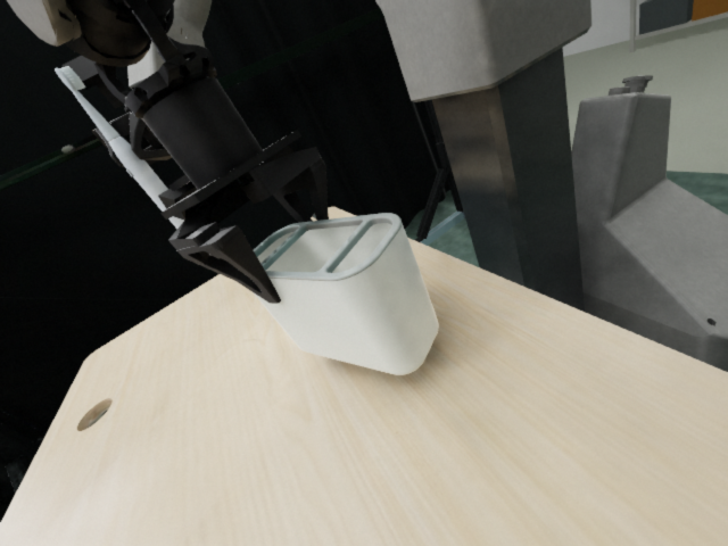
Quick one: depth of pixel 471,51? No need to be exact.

About 13 inches

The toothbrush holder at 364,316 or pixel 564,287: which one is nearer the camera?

The toothbrush holder at 364,316

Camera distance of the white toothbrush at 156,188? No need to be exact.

About 17 inches

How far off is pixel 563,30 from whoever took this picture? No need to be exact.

About 14 inches

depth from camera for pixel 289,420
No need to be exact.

About 12 inches

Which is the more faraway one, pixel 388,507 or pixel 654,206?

Pixel 654,206

